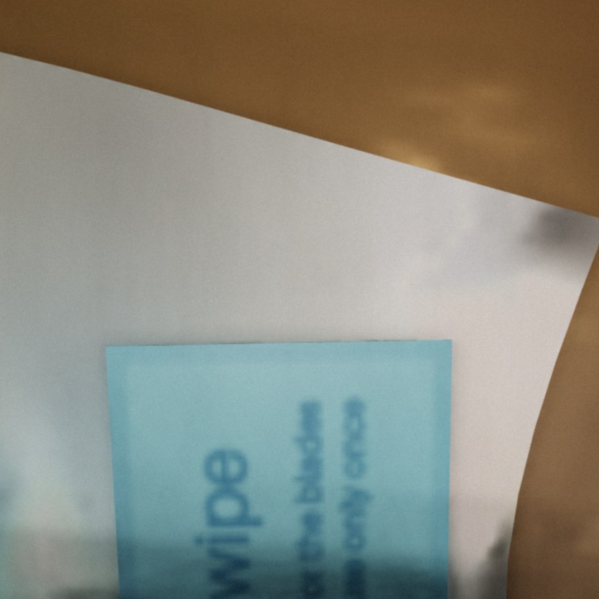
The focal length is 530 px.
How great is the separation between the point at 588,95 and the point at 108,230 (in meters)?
0.074

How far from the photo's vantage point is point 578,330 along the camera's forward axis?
81 millimetres

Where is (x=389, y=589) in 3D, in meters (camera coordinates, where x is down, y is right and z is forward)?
(0.045, 0.014, 0.080)

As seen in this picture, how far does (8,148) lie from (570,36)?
8.4cm

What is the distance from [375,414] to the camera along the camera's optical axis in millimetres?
78

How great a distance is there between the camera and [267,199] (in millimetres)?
79

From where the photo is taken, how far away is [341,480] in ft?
0.256

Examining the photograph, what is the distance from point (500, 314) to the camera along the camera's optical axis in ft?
0.262

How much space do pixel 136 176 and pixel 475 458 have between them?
0.067 meters

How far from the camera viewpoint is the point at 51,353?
78mm

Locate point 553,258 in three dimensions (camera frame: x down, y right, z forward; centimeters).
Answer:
(-0.6, 3.8, 7.9)

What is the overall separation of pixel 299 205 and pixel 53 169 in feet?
0.119

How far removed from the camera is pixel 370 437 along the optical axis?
78mm

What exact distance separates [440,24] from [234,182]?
0.125 ft

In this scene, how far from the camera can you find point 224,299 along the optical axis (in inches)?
3.11

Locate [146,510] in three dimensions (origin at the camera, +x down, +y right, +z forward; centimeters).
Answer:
(3.2, -2.3, 7.8)

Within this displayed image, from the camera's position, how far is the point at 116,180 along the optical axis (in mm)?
78
